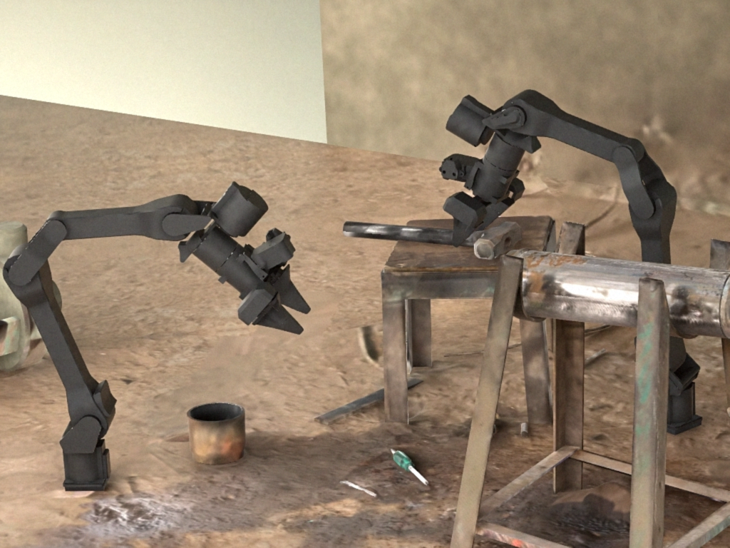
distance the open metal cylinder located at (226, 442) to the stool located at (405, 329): 0.35 m
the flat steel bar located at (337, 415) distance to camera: 4.54 m
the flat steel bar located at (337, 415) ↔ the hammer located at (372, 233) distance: 0.31 m
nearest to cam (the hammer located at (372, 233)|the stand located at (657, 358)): the stand
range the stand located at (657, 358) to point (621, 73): 1.98 m
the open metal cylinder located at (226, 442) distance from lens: 4.36 m
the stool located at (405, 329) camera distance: 4.45 m
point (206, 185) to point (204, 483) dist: 1.62 m
